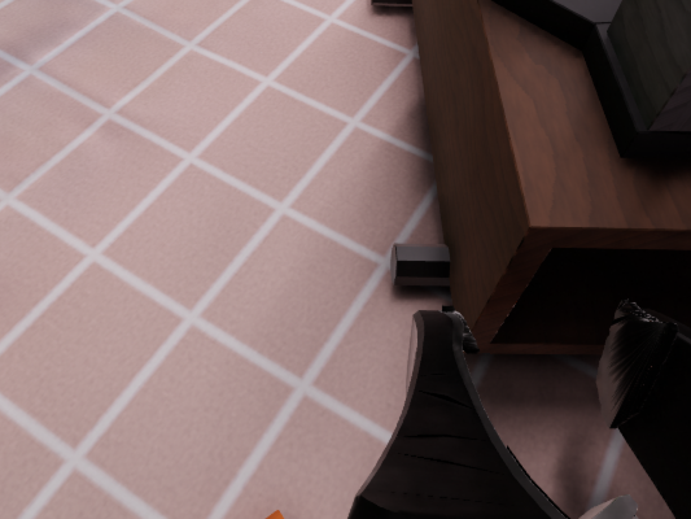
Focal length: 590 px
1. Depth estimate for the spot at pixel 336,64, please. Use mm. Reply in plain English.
Along the camera's viewing axis, the spot at pixel 336,64 is 238 millimeters out.
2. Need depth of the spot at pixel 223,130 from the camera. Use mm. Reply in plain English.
Looking through the camera, the spot at pixel 223,130 is about 215 millimeters away.
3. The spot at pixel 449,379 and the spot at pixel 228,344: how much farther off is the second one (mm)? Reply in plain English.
The depth gap between the spot at pixel 449,379 and the farther spot at pixel 228,344 is 80 millimeters.
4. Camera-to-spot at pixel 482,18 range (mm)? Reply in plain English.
Relative to the camera, the spot at pixel 482,18 sits at a depth of 148 millimeters.
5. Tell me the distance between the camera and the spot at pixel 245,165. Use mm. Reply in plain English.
The distance between the lens and the spot at pixel 245,165 is 207 millimeters.
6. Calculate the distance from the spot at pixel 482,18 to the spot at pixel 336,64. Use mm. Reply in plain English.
The actual distance between the spot at pixel 482,18 and the spot at pixel 336,64 is close to 100 millimeters.
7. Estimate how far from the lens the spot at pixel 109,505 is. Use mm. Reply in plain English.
From the viewpoint of this photo, the spot at pixel 109,505 is 145 millimeters away.
